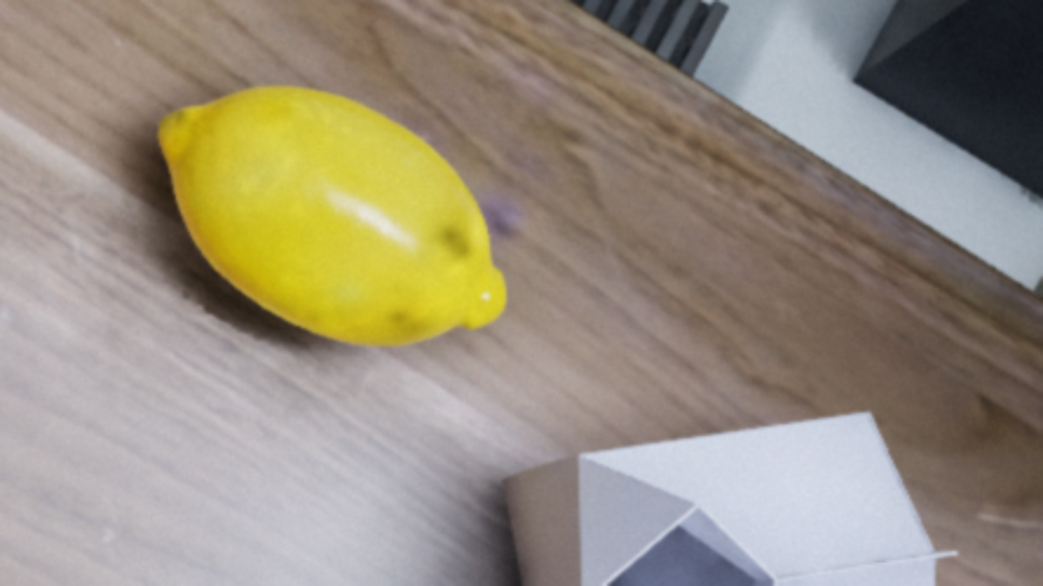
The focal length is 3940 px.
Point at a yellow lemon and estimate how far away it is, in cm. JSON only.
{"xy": [296, 242], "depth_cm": 98.0}
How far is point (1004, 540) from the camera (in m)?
1.05
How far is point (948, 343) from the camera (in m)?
1.06
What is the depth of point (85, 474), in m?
1.01
